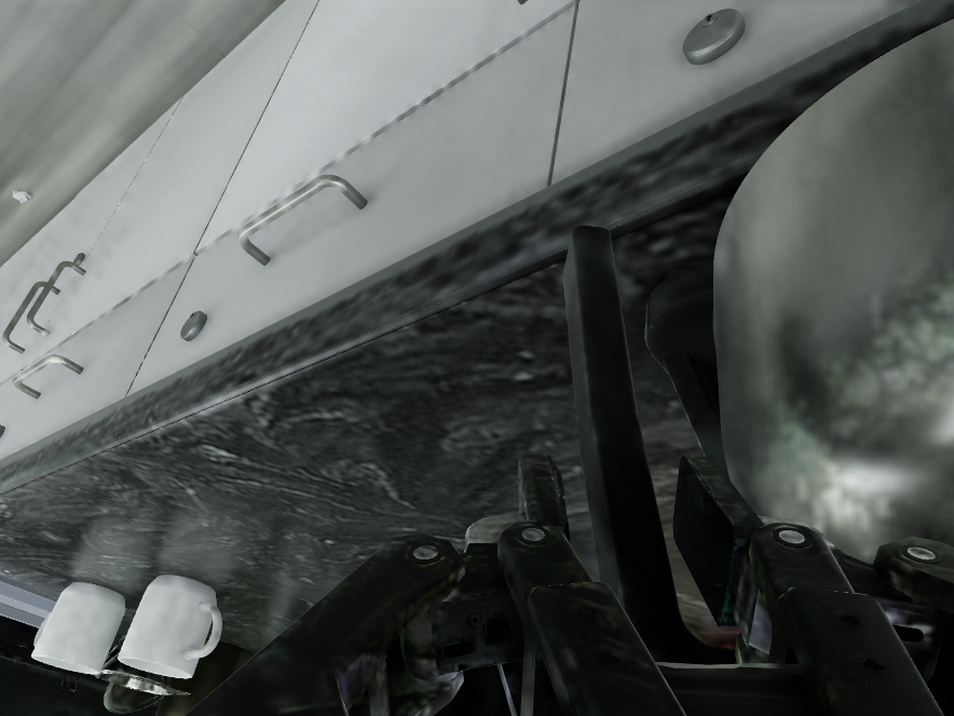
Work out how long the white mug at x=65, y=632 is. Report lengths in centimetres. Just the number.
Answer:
11.5
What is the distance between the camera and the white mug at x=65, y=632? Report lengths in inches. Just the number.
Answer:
32.7
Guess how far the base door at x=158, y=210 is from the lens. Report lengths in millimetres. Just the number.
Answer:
843
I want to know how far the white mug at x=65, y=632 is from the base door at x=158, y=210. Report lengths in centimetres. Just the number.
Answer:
50.1
